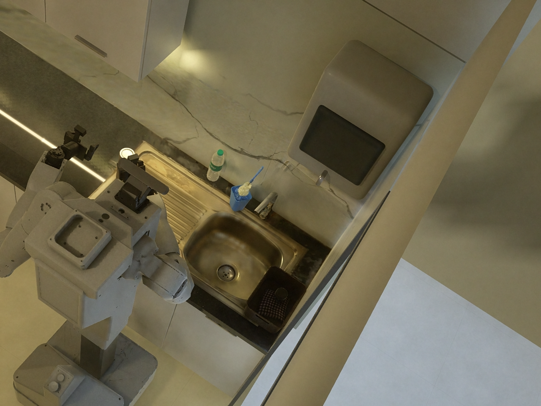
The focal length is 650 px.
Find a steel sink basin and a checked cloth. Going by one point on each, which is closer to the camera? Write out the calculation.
Steel sink basin: at (252, 248), depth ~ 309.5 cm
Checked cloth: at (271, 309), depth ~ 276.0 cm
Compare the depths: 276.0 < 309.5
Answer: checked cloth
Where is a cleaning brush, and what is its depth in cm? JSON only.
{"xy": [244, 188], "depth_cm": 285.3}
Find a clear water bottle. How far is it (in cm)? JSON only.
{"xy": [212, 174], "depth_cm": 301.0}
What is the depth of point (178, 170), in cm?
304.5
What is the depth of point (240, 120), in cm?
274.1
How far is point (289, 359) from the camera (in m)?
1.349
